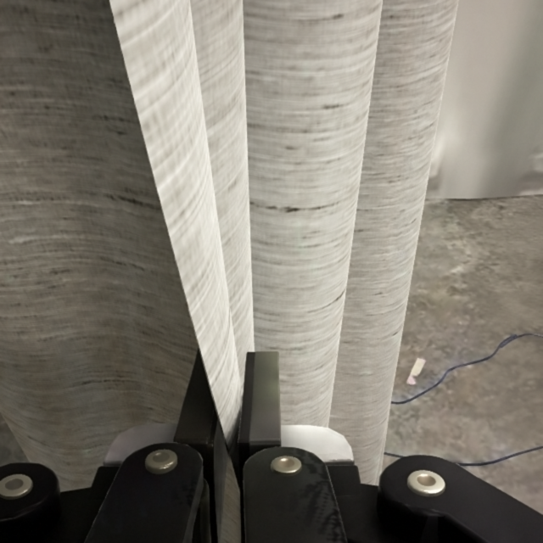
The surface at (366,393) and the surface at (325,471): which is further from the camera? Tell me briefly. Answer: the surface at (366,393)
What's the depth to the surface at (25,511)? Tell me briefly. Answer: Looks like 7.4 cm.
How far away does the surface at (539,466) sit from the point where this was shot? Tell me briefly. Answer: 150.5 cm or so.
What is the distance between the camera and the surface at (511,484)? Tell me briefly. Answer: Looks like 147.3 cm.
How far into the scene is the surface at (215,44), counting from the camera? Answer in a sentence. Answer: Its depth is about 9.6 cm.
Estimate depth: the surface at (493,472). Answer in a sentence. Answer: I'd estimate 149.4 cm.
